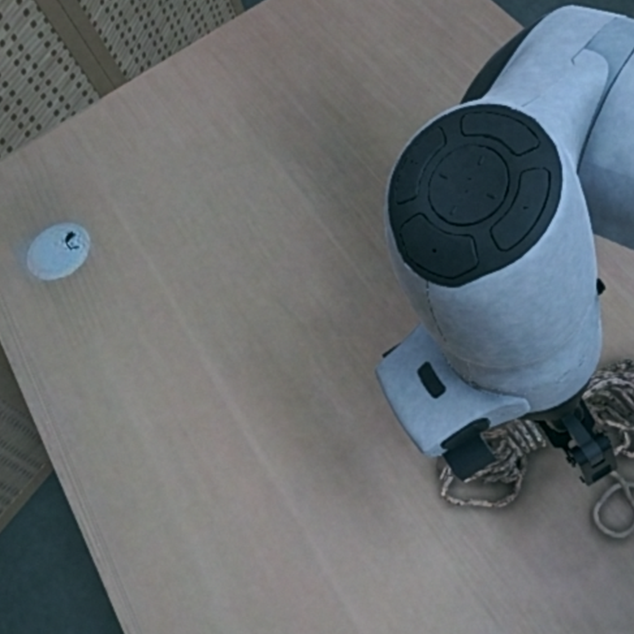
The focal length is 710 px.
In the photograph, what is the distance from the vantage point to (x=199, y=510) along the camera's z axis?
65.5cm

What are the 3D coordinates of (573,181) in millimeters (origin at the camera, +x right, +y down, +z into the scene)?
(95, -50, 261)

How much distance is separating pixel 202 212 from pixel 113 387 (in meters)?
0.22

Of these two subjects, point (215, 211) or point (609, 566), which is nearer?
point (609, 566)

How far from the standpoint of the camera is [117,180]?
0.88 m

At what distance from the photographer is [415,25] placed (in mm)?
884

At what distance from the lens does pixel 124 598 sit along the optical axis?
2.079 ft

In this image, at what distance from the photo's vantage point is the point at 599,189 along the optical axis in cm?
30.6

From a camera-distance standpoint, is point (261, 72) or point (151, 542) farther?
point (261, 72)

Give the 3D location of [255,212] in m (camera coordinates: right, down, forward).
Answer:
(-0.066, -0.114, 0.804)

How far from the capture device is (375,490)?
0.62 metres

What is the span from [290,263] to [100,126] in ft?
1.11

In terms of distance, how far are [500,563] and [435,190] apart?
0.40 metres

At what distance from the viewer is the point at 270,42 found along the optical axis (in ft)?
3.04

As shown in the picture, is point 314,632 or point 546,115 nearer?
point 546,115

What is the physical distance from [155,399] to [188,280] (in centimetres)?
13.6

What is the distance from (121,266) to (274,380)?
0.777 ft

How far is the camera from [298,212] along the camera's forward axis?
0.79 metres

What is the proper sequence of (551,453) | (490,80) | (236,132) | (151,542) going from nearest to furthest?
(490,80), (551,453), (151,542), (236,132)

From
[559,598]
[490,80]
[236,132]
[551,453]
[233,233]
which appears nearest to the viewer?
[490,80]

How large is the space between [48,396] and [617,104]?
633 millimetres

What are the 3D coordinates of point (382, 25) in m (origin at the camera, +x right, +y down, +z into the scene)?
(0.081, -0.358, 0.897)

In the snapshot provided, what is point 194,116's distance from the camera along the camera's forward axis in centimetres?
89.7
